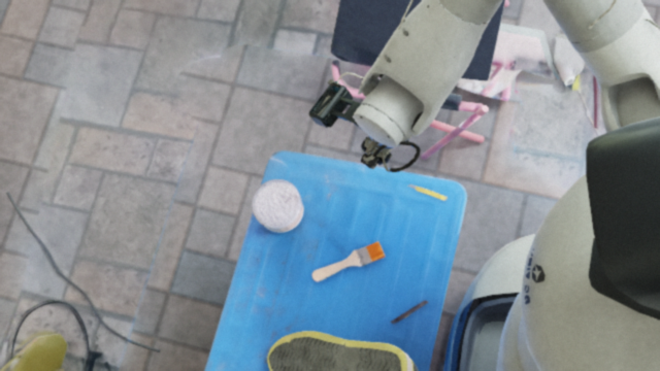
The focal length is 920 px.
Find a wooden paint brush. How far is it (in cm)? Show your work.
Position in the image: (374, 255)
Endpoints: (311, 275), (382, 249)
Apparent size = sqrt((382 - 311)^2 + (275 - 249)^2) = 76 px
Physical size: about 13.9 cm
Distance = focal length * physical size / apparent size = 920 * 13.9 / 76 = 168.3 cm
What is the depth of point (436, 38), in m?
1.15
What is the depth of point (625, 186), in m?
0.74
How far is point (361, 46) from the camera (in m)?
2.08
